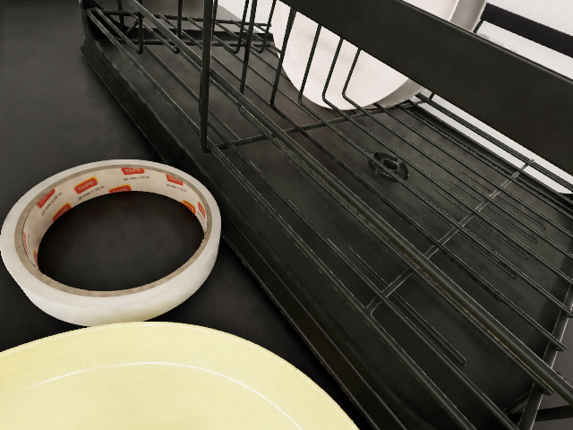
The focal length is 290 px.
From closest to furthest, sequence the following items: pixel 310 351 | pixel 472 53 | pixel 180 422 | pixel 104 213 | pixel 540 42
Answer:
1. pixel 472 53
2. pixel 180 422
3. pixel 310 351
4. pixel 104 213
5. pixel 540 42

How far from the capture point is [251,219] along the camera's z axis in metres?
0.17

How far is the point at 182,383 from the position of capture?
0.371 ft

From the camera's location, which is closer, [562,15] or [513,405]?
[513,405]

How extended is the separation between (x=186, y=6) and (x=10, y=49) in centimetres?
27.4

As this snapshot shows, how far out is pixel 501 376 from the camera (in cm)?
14.1

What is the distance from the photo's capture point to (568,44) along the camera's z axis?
0.803ft

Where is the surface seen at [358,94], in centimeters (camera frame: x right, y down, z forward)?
(6.8, -11.4, 27.8)

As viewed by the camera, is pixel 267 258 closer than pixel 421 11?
No

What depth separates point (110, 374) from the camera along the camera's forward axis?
0.11m

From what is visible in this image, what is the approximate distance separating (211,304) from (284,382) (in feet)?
0.16

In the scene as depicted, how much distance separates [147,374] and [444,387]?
12.5cm

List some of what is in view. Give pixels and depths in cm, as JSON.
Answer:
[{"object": "black dish rack", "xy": [509, 109], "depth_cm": 5.8}]

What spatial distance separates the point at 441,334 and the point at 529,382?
0.04 metres

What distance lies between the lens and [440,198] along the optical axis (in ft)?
0.77

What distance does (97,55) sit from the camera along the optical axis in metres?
0.25

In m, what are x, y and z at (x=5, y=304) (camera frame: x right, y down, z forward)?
(-0.115, 0.036, 0.120)

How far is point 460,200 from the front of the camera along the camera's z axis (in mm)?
195
